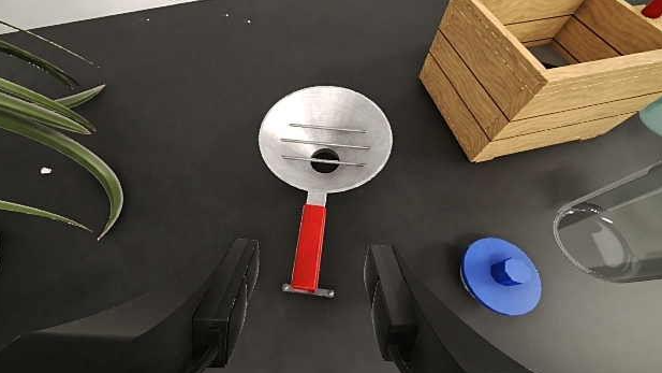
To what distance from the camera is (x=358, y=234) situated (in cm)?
22.9

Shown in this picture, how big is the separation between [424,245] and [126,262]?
0.258 metres

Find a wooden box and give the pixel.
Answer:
(573, 47)

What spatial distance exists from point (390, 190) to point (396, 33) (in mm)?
256

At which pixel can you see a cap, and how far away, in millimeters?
(499, 289), 189 millimeters

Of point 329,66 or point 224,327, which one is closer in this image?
point 224,327

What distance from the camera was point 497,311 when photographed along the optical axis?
7.19 inches

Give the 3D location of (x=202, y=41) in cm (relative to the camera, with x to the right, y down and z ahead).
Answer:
(-18.5, -20.8, 34.6)

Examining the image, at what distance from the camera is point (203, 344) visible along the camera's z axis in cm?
7.2

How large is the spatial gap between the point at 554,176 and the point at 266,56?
0.361m

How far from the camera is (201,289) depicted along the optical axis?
7.5 cm

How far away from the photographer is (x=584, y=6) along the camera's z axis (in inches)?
10.56

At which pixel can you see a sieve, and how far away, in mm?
(363, 152), 233 mm

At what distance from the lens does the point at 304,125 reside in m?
0.236

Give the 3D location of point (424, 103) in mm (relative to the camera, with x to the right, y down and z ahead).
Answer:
(111, -100, 303)

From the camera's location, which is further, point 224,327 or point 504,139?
point 504,139

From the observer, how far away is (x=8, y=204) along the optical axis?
0.421 ft

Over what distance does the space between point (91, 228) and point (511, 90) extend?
0.377 meters

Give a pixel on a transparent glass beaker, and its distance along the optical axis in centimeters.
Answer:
[624, 220], 17.6 centimeters

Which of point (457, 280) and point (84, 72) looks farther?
point (84, 72)

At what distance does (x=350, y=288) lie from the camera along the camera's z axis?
0.685ft
